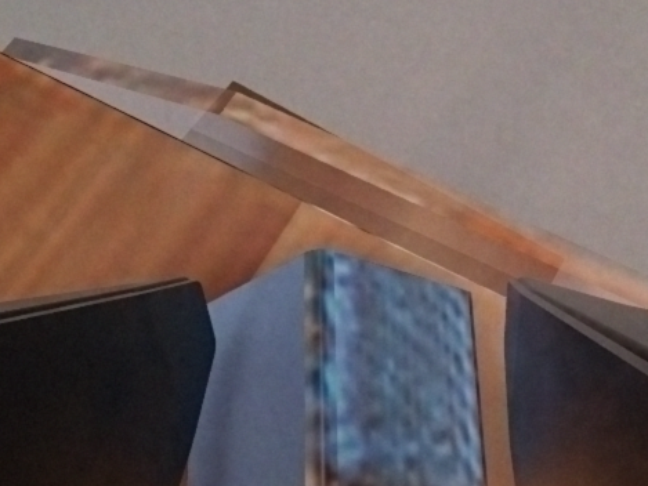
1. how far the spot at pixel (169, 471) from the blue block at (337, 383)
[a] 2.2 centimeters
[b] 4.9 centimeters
[a]
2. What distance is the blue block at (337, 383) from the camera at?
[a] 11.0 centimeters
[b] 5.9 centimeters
[a]
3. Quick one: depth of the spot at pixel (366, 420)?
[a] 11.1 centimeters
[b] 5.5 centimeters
[a]
